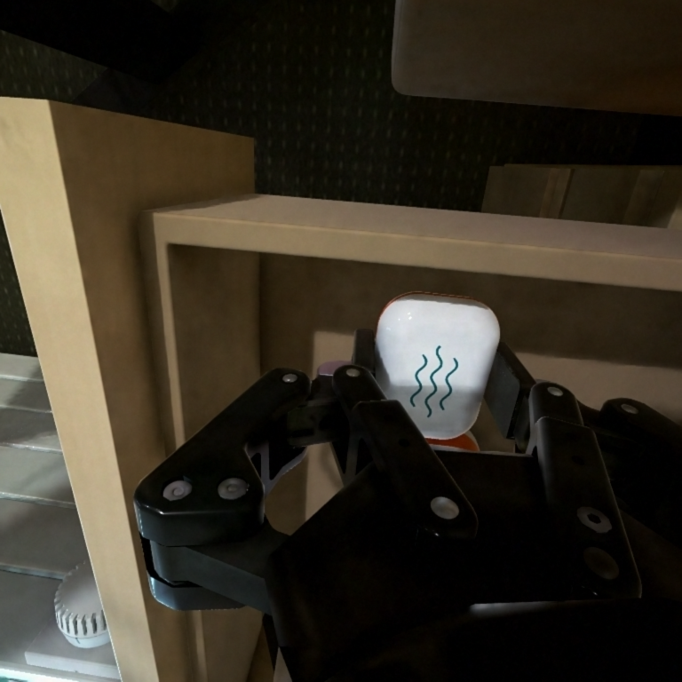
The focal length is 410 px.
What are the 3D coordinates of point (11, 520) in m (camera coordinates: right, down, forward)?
(-0.334, 0.182, 0.411)

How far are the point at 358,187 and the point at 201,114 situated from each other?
0.293 meters

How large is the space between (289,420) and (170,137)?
0.098 m

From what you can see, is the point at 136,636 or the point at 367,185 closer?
the point at 136,636

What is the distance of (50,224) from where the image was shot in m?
0.095

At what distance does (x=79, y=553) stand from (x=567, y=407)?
45.2cm

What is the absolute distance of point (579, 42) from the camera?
296 millimetres

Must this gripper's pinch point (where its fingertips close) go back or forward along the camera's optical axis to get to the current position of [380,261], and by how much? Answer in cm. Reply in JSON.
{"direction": "back", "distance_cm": 5.7}

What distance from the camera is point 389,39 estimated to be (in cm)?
62.0

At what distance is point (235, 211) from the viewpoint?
0.129 metres

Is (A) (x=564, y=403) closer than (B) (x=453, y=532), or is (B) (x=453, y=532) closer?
(B) (x=453, y=532)

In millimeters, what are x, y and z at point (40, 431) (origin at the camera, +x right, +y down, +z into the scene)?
(-397, 119, 536)

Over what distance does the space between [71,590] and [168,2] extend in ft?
2.592

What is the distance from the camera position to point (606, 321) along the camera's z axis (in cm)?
20.3

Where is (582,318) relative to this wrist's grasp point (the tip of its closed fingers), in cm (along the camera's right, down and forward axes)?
(8.6, -1.6, 3.4)

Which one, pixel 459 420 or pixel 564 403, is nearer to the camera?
pixel 564 403

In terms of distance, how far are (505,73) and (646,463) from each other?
42.6 centimetres

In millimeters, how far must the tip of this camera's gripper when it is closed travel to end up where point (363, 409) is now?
79

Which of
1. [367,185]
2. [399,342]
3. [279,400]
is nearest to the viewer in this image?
[279,400]

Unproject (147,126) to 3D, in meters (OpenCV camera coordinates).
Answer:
(-0.056, -0.063, 0.119)

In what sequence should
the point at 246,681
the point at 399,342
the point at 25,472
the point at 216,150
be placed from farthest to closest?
the point at 25,472, the point at 246,681, the point at 216,150, the point at 399,342

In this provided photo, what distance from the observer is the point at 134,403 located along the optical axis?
128 millimetres

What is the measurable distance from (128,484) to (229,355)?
0.067 metres

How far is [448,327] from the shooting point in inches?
5.47

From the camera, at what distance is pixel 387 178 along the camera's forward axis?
69.8cm

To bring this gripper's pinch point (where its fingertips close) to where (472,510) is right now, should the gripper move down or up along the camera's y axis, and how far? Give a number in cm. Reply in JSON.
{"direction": "down", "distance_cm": 2.4}

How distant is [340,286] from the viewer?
0.691 ft
